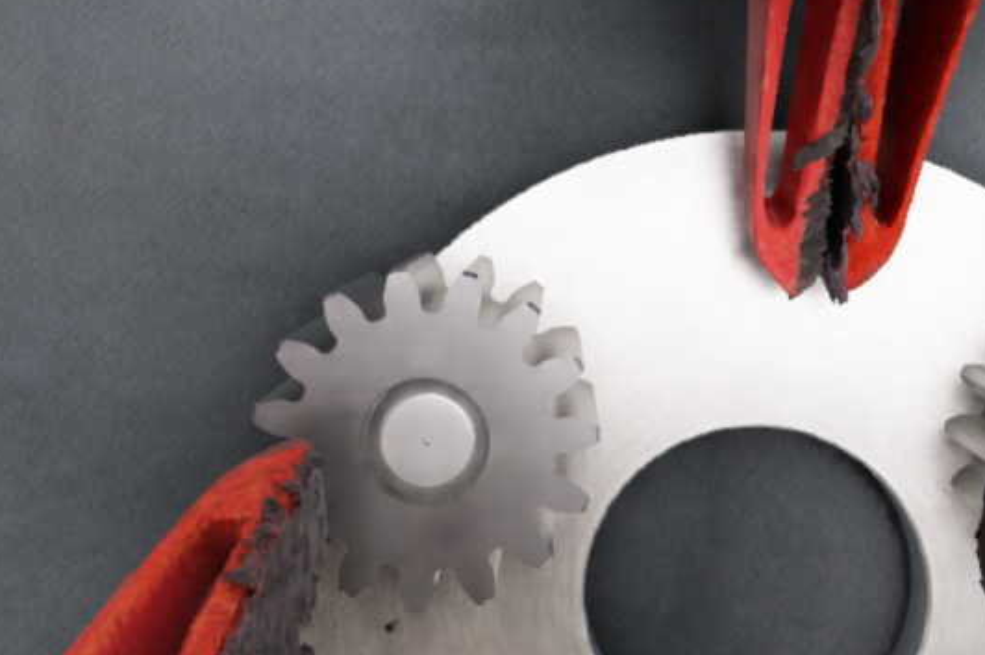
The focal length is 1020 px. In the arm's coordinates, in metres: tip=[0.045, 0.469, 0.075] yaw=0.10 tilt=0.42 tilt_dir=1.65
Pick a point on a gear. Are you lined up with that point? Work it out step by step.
Gear: at (482, 356)
Going straight down, the gripper lands at: (618, 399)
Offset right in the image ≈ -0.018 m
Offset up in the image ≈ 0.011 m
Image right, in the arm's axes = (cos(yaw), sin(yaw)) = (cos(0.10), sin(0.10)) = (0.995, 0.100)
Image up, in the arm's axes = (-sin(yaw), cos(yaw)) = (-0.100, 0.995)
Move = offset right * image right + offset up * image up = -0.018 * (0.995, 0.100) + 0.011 * (-0.100, 0.995) = (-0.019, 0.009) m
New position = tip + move = (0.045, 0.469) + (-0.019, 0.009) = (0.026, 0.478) m
Distance to move = sqrt((-0.019)^2 + 0.009^2) = 0.021 m
Lined up (within 0.02 m)? 0.021 >= 0.02, so no
